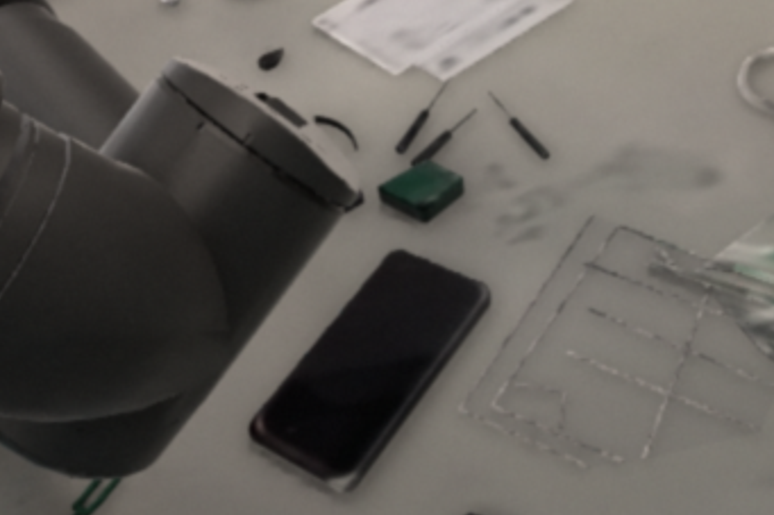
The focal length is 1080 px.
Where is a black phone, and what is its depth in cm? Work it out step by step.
Location: (339, 450)
Edges: (295, 466), (442, 265)
Size in pixels = √((442 − 295)² + (466 − 265)²) = 249 px
Real size ≈ 15.8 cm
Depth = focal length × real size ÷ size in pixels = 1080 × 15.8 ÷ 249 = 68.5 cm
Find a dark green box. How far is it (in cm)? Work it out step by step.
Location: (421, 187)
Edges: (394, 208), (455, 174)
Size in pixels = √((455 − 394)² + (208 − 174)²) = 70 px
Real size ≈ 4.9 cm
Depth = focal length × real size ÷ size in pixels = 1080 × 4.9 ÷ 70 = 75.6 cm
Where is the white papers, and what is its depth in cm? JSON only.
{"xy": [391, 30], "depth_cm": 88.7}
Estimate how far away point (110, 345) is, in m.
0.282
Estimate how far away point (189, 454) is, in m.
0.647
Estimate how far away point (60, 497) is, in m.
0.636
